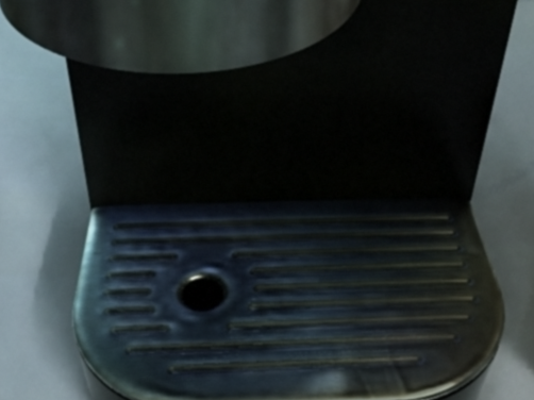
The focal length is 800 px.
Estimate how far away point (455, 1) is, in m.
0.35
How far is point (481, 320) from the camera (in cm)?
35.7
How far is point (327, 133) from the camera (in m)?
0.39
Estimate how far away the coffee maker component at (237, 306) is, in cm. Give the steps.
Actual size: about 19.5 cm
Opposite edges: (72, 311), (502, 300)
Size in pixels = sqrt((502 - 72)^2 + (311 - 300)^2) = 430 px
Distance from the camera = focal length * actual size / size in pixels = 800 * 19.5 / 430 = 36.3 cm
